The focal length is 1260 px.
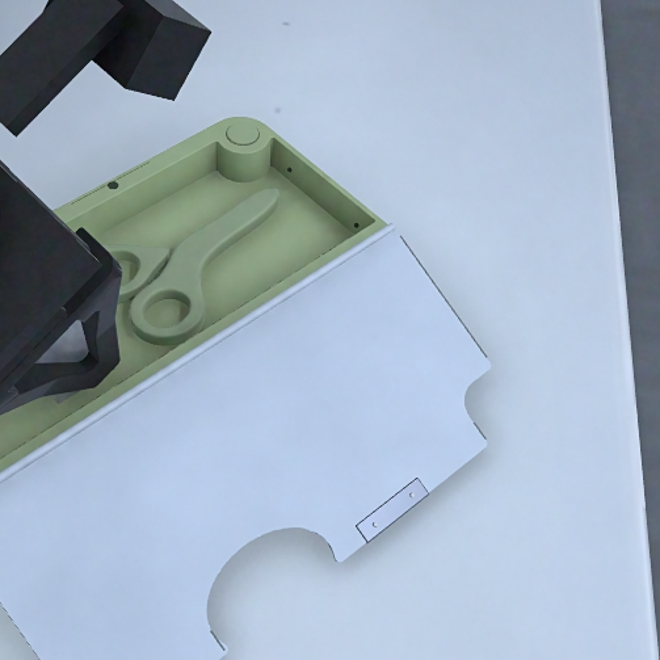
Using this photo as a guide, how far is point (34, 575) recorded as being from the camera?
40.8 cm

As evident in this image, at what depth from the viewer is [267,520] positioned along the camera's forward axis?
1.447 ft

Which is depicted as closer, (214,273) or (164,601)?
(164,601)

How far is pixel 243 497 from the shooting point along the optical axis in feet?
1.445

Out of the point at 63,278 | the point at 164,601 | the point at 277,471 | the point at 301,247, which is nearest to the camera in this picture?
the point at 63,278

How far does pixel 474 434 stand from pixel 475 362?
0.029 meters

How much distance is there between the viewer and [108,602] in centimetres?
41.3

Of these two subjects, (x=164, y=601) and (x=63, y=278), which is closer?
(x=63, y=278)

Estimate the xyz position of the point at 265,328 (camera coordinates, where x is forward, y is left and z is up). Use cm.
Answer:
(46.3, 2.4, 0.0)

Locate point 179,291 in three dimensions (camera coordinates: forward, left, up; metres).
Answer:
(0.483, 0.058, 0.015)

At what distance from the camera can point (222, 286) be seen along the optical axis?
49.4 cm

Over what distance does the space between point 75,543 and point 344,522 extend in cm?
9.6

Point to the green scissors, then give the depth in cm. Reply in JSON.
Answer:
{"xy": [186, 278], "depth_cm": 48.7}

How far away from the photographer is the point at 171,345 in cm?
47.4

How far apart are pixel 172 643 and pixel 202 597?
0.060 ft

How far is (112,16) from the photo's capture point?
35.9 centimetres

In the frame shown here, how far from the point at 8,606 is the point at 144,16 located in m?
0.189

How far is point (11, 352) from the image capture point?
35.2 cm
